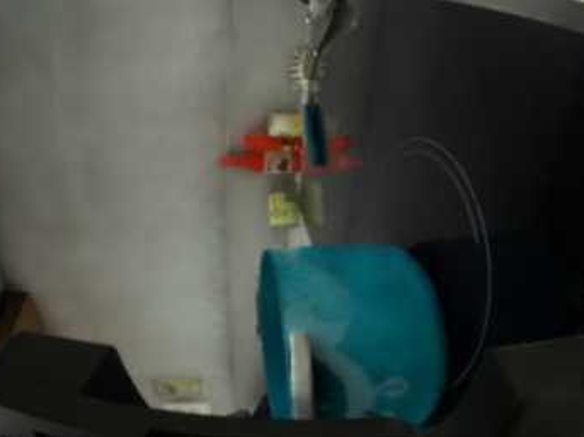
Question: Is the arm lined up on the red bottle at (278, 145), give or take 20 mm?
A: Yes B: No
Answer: B

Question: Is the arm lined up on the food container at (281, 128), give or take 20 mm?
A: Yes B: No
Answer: B

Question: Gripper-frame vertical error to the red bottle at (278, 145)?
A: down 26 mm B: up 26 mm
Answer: B

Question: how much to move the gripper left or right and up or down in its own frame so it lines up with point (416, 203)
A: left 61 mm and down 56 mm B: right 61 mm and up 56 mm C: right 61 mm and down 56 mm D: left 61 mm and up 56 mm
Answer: B

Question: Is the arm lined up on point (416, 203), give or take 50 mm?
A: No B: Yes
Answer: A

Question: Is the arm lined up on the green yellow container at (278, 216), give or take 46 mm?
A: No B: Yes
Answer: A

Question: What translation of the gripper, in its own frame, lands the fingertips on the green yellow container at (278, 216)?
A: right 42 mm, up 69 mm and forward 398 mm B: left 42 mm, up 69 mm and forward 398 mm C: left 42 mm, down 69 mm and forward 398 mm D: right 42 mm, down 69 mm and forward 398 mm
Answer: C

